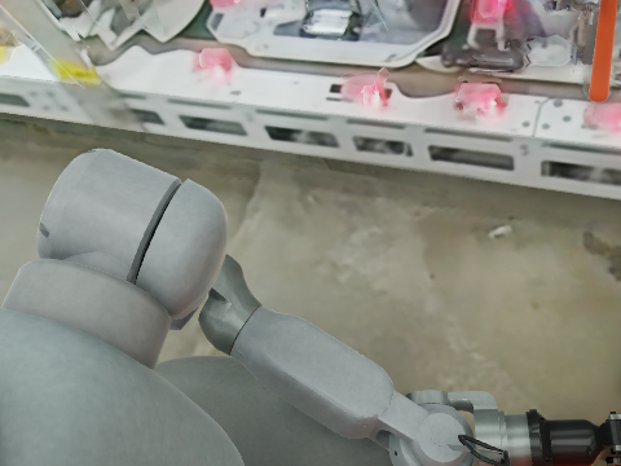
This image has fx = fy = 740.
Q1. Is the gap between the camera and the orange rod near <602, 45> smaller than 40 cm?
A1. no

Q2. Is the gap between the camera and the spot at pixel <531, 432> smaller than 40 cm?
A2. no

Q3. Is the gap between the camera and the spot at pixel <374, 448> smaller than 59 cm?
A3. no

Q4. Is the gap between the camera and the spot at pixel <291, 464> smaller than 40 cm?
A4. no

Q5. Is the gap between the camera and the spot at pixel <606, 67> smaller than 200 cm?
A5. yes

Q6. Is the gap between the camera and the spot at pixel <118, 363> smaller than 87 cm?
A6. yes

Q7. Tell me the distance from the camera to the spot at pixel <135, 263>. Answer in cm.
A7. around 50.2 cm

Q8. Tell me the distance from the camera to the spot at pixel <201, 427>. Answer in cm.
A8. around 51.0 cm

